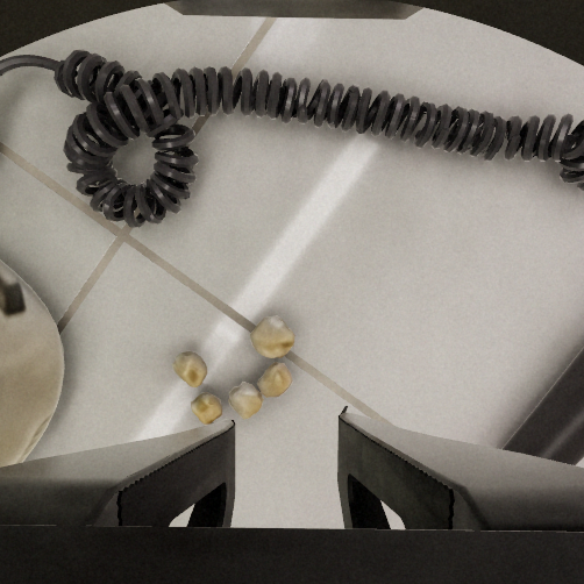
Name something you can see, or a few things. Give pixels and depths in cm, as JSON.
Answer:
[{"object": "loose crown", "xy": [191, 363], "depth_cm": 16.2}]

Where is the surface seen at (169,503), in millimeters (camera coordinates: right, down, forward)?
(-15, 26, 52)

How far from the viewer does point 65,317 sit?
17.0cm

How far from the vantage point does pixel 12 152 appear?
165 millimetres

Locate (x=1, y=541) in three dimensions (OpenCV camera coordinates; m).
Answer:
(-0.019, 0.017, 0.029)

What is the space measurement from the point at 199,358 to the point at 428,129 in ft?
0.385

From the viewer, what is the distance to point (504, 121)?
149 millimetres

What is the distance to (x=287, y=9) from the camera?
0.103 feet

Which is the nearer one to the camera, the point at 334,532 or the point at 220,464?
the point at 334,532

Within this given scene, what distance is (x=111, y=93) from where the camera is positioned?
13.3 cm

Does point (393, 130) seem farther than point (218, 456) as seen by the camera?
Yes

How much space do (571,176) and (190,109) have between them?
5.31 inches

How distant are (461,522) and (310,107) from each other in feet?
0.485

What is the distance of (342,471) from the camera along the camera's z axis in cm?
9.5

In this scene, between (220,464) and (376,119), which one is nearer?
(220,464)

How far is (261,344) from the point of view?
16.1 cm

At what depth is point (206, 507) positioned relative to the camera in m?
0.090

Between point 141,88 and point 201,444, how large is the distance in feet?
0.375
